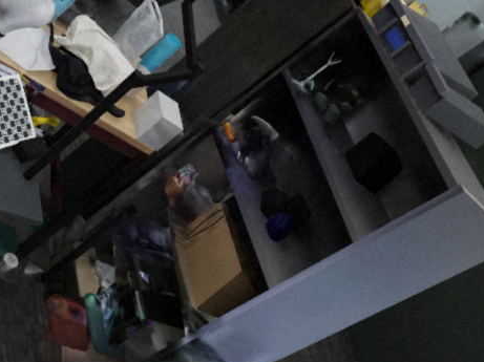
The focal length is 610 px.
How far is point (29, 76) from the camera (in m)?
2.16
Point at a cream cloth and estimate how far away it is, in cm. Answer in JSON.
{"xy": [97, 50], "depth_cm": 229.0}
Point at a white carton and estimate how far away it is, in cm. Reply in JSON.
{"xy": [166, 115], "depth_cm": 239.9}
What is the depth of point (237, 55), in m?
2.82
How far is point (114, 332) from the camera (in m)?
2.61
